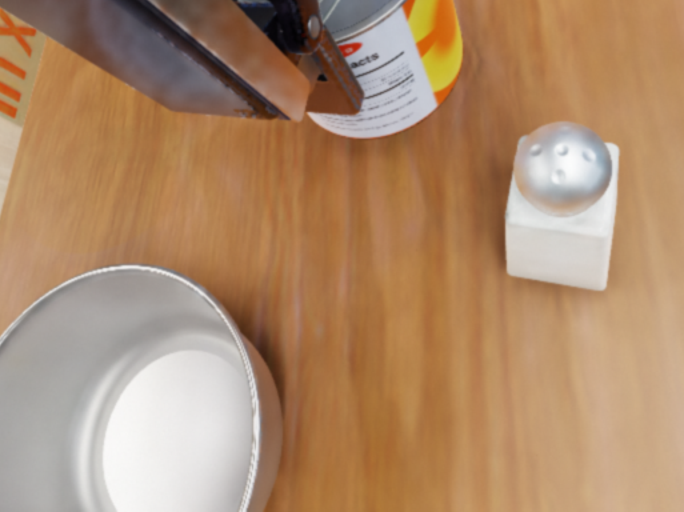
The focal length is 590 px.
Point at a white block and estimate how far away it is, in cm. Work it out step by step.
Position in the image: (572, 218)
Edges: (508, 196), (615, 210)
Apparent span = √((615 - 508)² + (210 - 196)²) = 108 px
Actual span ≈ 3.3 cm
Distance from the camera = focal length × actual span / apparent span = 590 × 3.3 / 108 = 18.0 cm
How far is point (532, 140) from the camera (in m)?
0.158
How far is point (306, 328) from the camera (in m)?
0.238
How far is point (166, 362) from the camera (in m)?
0.247
